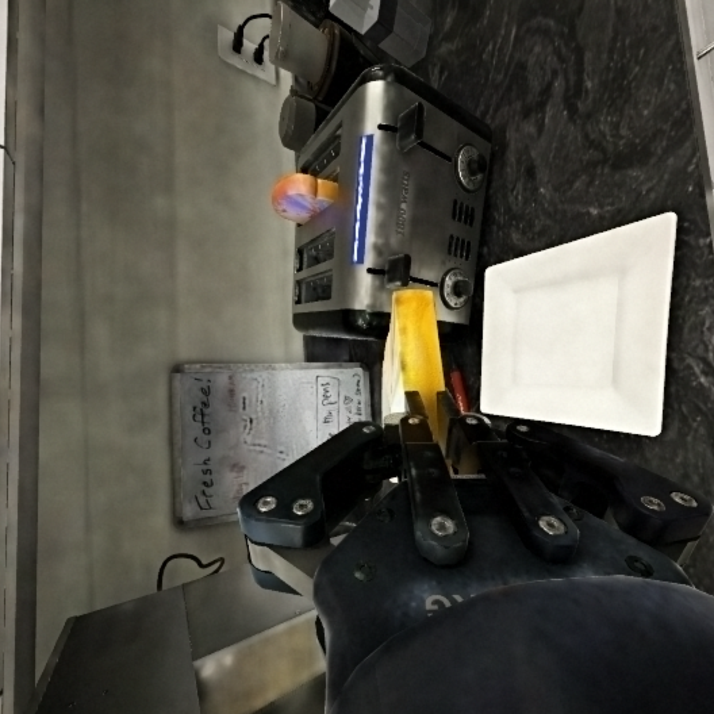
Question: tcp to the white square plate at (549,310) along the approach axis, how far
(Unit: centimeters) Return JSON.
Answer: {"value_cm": 18.9}

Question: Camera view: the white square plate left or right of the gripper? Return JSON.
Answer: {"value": "right"}

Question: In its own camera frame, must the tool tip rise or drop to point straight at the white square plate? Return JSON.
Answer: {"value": "up"}

